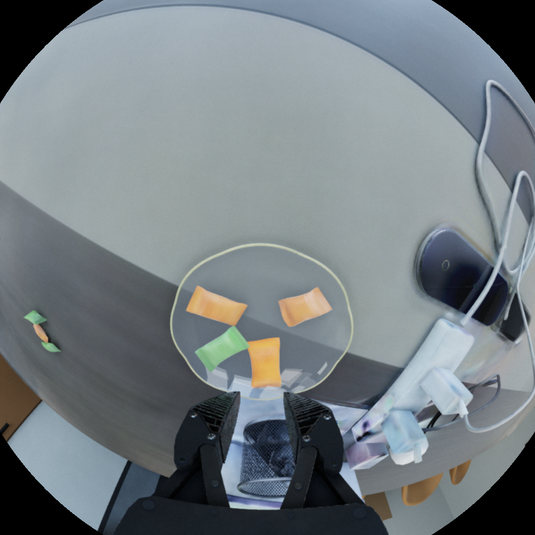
the orange candy at (269, 372) lateral offset from the gripper axis: right by 7 mm
sideways alignment to the white power strip at (443, 340): right by 201 mm
the black mesh pen holder at (271, 438) distance (gripper tips): 106 mm
sideways alignment to pixel (389, 390): right by 165 mm
forward gap from fingertips along the gripper's axis to the orange candy at (269, 372): 26 mm
up/down move to align with the orange candy at (269, 372) (tool frame): up by 11 mm
pixel (152, 254) horizontal side vs hand: left
pixel (364, 238) lateral offset from jaws: right by 89 mm
